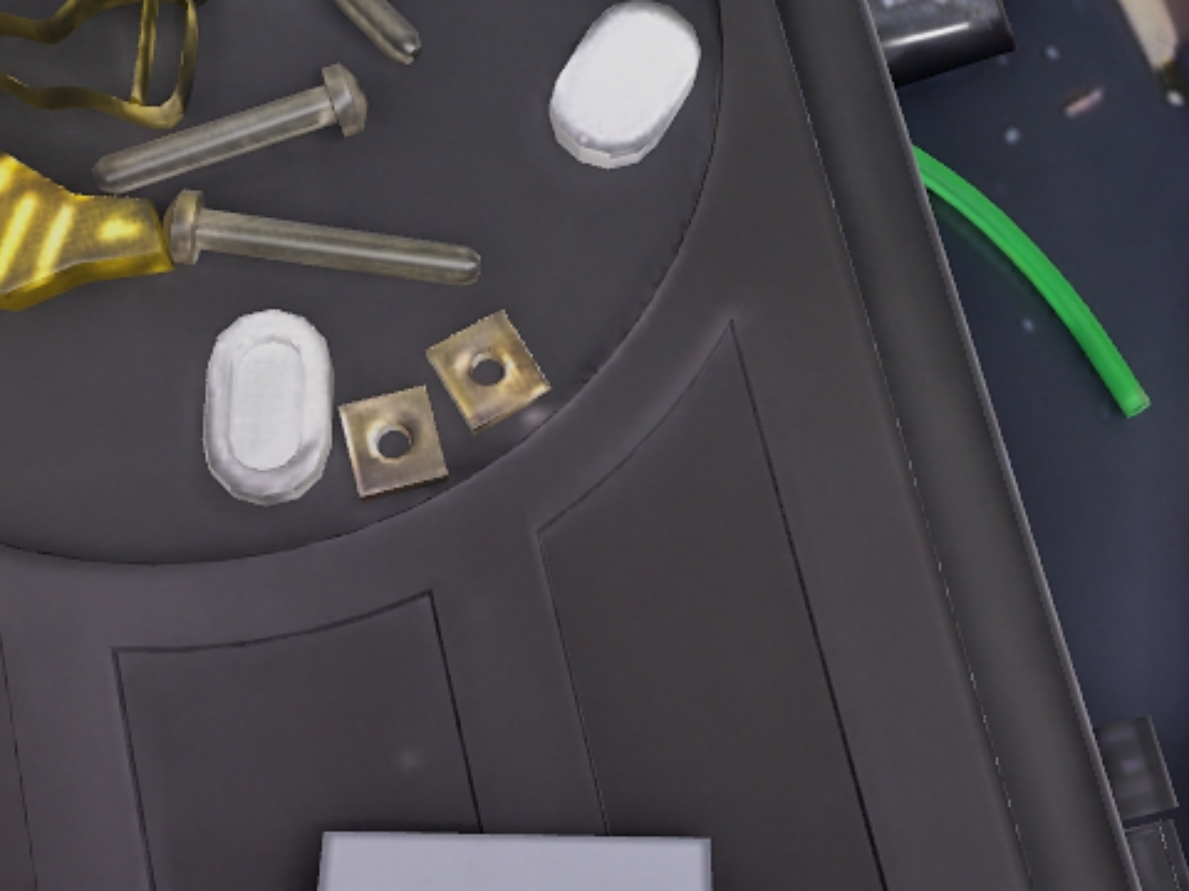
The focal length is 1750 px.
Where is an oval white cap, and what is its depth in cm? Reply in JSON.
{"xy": [590, 115], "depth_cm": 14.2}
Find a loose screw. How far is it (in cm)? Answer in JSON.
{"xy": [387, 258], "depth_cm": 13.7}
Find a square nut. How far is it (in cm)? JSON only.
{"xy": [382, 417], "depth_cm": 13.5}
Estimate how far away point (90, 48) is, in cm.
14.4
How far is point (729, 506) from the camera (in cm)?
13.5
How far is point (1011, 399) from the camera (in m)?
0.202
